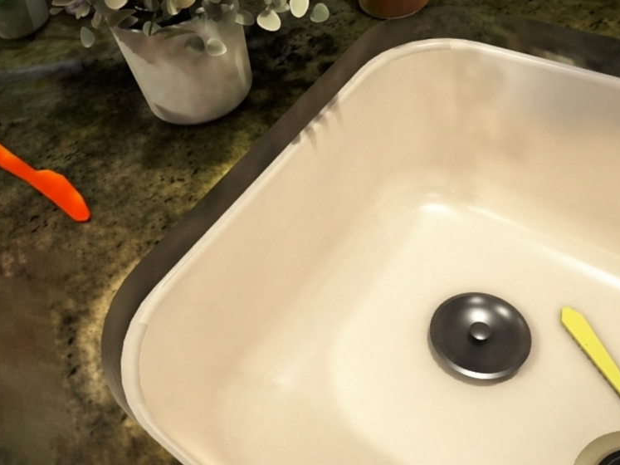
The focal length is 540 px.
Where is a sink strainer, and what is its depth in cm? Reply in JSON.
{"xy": [472, 326], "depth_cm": 50.1}
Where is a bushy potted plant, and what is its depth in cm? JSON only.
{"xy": [190, 78], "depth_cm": 39.9}
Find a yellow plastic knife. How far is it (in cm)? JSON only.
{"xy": [613, 374], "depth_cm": 46.9}
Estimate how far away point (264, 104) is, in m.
0.440
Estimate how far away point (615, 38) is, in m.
0.408
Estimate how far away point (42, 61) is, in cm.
54.6
